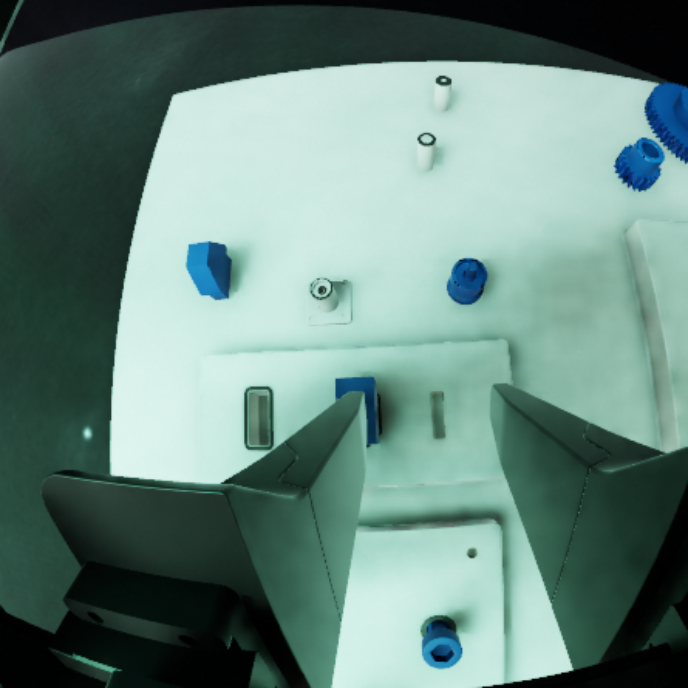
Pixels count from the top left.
1. How far off is the small blue stepped cylinder seen at x=469, y=286 from the fingertips in each gripper direction?
A: right: 0.7 in, up: 0.8 in, forward: 2.0 in
B: right: 0.7 in, down: 0.8 in, forward: 2.0 in
A
2. Can you tell me how I should move the hand, sideways, vertically and forward or back, to get to the small blue gear?
A: left: 4.2 in, up: 3.0 in, forward: 3.1 in
B: right: 4.2 in, up: 3.0 in, forward: 3.1 in
C: left: 4.2 in, down: 3.0 in, forward: 3.1 in
D: right: 4.2 in, down: 3.0 in, forward: 3.1 in
B
3. How far are the tips of the gripper jaws from the small blue block seen at x=209, y=258?
A: 3.8 in
B: 1.1 in
C: 2.1 in
D: 7.0 in
A
